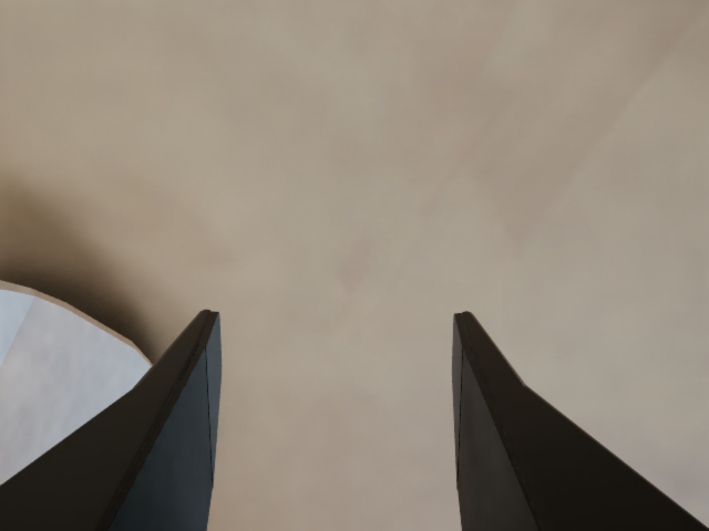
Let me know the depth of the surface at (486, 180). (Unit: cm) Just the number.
27.5
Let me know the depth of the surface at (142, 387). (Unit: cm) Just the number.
11.1
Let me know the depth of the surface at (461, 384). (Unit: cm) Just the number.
12.6
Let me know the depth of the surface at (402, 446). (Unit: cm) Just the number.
32.6
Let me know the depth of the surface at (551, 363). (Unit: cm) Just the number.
30.7
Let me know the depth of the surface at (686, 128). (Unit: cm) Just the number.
26.6
